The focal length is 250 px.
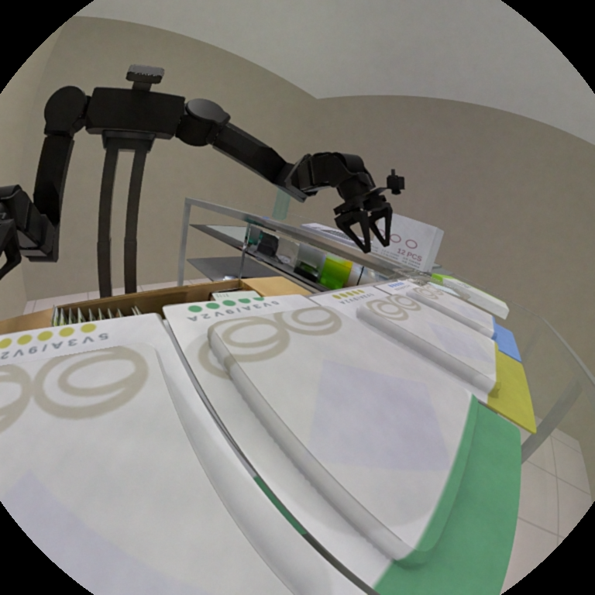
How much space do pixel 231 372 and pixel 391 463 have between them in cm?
6.7

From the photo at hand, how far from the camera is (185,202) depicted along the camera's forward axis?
1.40 meters

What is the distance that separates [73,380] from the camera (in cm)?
5.5

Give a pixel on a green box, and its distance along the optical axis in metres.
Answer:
(340,269), 0.838 metres

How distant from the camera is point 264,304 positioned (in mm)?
170

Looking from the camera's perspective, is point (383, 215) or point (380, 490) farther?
point (383, 215)

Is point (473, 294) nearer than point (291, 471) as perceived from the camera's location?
No

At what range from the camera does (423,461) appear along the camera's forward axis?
6.1 centimetres

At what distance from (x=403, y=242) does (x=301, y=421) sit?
676 millimetres

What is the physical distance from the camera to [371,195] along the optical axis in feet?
1.40

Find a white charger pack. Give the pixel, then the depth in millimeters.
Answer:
[284, 400], 79 millimeters

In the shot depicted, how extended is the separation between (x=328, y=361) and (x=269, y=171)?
71.5 cm

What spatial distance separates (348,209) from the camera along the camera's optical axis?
1.544 ft

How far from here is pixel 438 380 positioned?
108 mm

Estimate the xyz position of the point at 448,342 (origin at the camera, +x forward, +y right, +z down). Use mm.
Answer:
(154, 109, 32)

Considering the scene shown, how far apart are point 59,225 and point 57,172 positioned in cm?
15.4

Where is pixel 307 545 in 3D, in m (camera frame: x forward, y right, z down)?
(0.041, 0.002, 0.063)

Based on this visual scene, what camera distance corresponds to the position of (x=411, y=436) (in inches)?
2.81

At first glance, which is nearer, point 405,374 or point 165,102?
point 405,374
